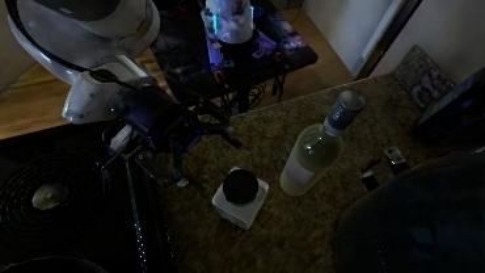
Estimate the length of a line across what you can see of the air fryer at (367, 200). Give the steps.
True span ≈ 19.2 cm
Endpoints: (349, 239), (395, 145)
Span in the image = √((395 − 349)² + (239 − 145)²) = 105 px
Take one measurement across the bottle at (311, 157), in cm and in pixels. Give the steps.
True span ≈ 7.0 cm
Endpoints: (296, 142), (326, 172)
Span in the image = √((326 − 296)² + (172 − 142)²) = 42 px
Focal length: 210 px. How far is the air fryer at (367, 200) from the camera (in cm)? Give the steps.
Distance = focal length × true span / span in the image = 210 × 19.2 / 105 = 38.4 cm
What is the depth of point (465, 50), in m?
0.540
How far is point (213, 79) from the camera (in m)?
0.751
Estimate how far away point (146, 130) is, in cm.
29.7
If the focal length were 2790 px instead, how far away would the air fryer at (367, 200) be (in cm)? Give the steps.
Distance = focal length × true span / span in the image = 2790 × 19.2 / 105 = 510.2 cm
